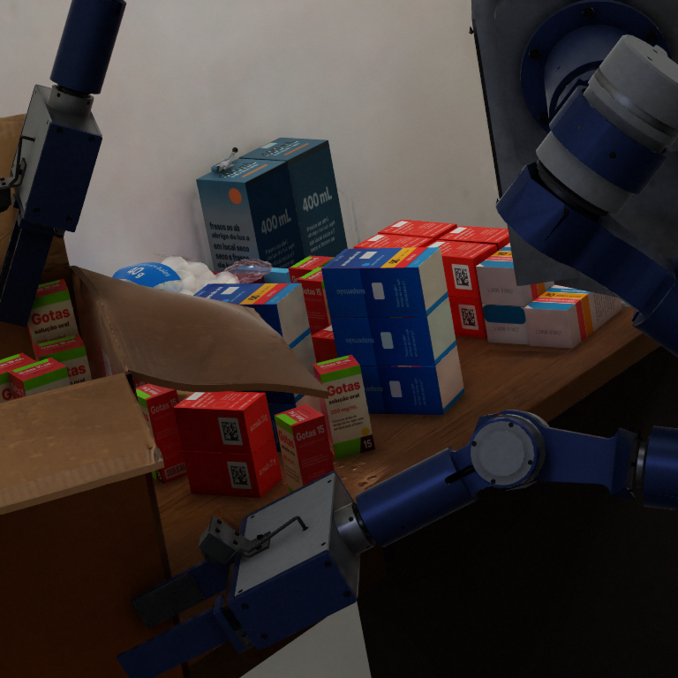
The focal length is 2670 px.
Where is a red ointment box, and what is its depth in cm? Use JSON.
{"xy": [205, 476], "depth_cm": 250.3}
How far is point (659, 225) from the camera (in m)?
2.154
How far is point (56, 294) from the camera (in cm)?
224.5
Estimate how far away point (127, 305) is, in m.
2.198
